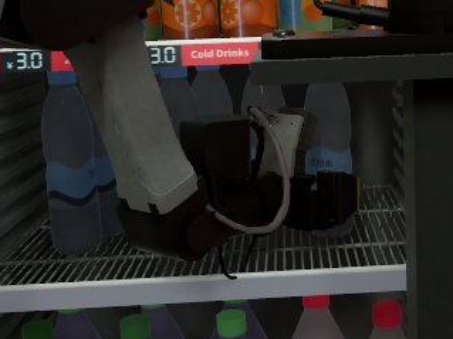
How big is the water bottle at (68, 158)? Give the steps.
True size ≈ 19.4 cm
Opposite edges: (62, 85), (78, 253)
Size in pixels = √((78 − 62)² + (253 − 85)²) = 169 px
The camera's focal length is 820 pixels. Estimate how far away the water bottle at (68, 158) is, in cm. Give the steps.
Depth = focal length × true size / size in pixels = 820 × 19.4 / 169 = 94.1 cm
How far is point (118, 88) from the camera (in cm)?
68.7
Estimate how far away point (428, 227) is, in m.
0.445
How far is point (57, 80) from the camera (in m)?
0.913
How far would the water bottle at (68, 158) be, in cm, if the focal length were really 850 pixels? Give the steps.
Depth = focal length × true size / size in pixels = 850 × 19.4 / 169 = 97.6 cm
